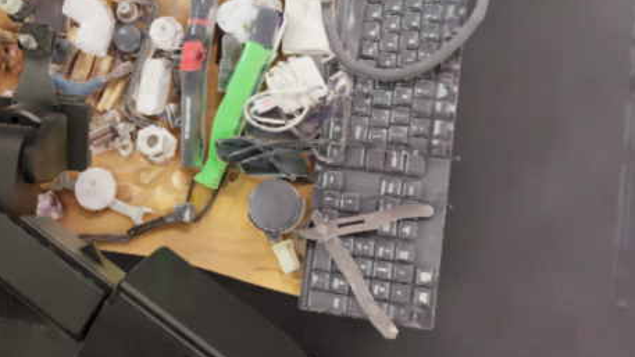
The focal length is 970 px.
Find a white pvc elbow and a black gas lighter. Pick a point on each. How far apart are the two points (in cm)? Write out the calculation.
White pvc elbow: at (102, 29), depth ≈ 101.3 cm
Black gas lighter: at (207, 9), depth ≈ 99.7 cm
Gap across the image ≈ 11.2 cm
Depth gap = 101.3 - 99.7 = 1.6 cm
Distance = √(gap across the image² + depth gap²) = √(11.2² + 1.6²) = 11.3 cm
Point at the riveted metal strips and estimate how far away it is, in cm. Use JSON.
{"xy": [399, 211], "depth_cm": 93.0}
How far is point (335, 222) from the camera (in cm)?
93.9
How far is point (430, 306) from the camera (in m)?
0.918
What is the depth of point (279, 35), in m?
0.968
